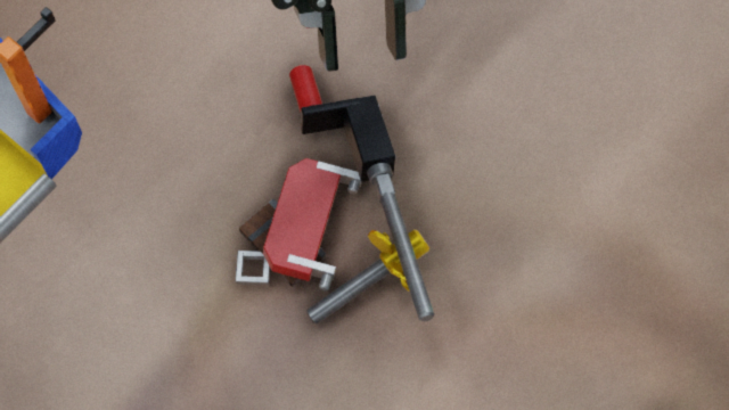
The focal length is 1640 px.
The crank at (361,124) lies at roughly 94.2 cm from the camera.
The point at (457,320) is at a depth of 92.6 cm.
Between the propeller at (365,277) and the rudder at (287,235), the distance is 5.1 cm.
Straight-line distance, the crank at (361,124) to the point at (604,50): 15.9 cm.
Along the camera's viewing axis, the point at (650,314) is 92.5 cm out.
The distance from the camera to the propeller at (365,277) is 91.6 cm.
The image puts the point at (604,50) at a depth of 98.4 cm.
